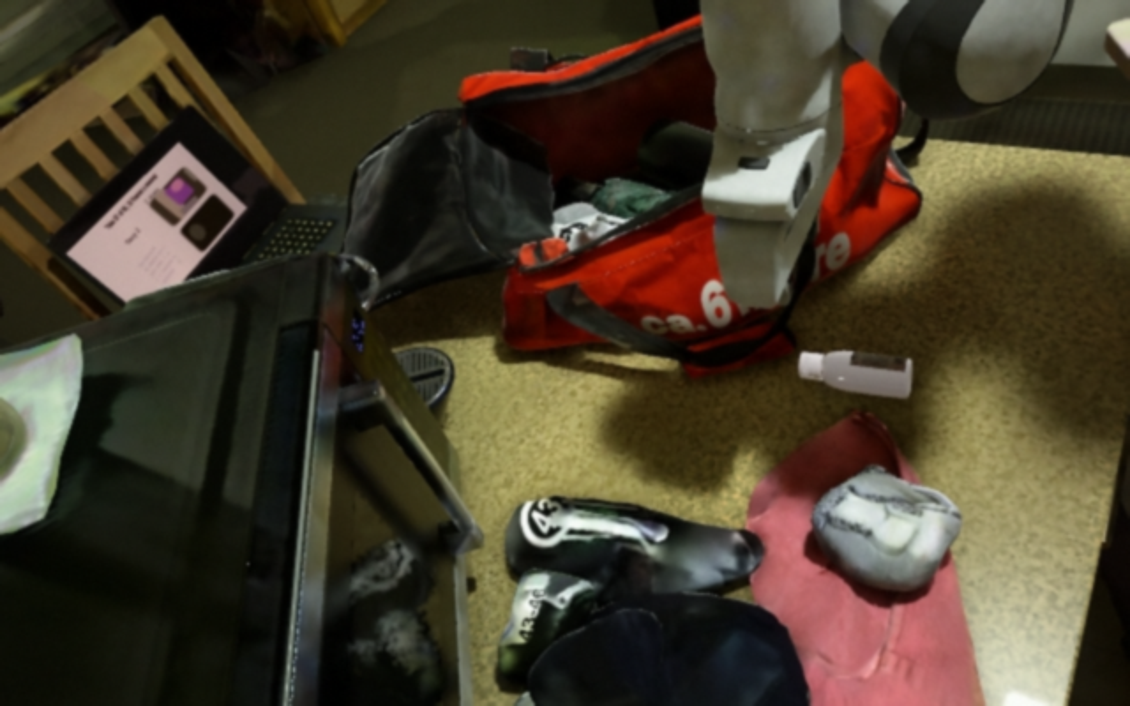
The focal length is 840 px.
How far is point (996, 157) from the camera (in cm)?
92.2
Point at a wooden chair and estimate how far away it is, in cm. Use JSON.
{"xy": [18, 157], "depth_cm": 128.0}
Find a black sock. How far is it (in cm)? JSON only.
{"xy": [647, 548], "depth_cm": 69.6}
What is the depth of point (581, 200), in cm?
101.3
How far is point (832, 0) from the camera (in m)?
0.524
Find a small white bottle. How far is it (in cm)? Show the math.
Position in the image: (888, 375)
Edge pixels: (821, 367), (910, 379)
Size in pixels = √((910 - 821)² + (379 - 367)²) = 90 px
Physical size ≈ 7.6 cm
Distance from the camera = focal length · physical size / size in pixels = 840 · 7.6 / 90 = 70.9 cm
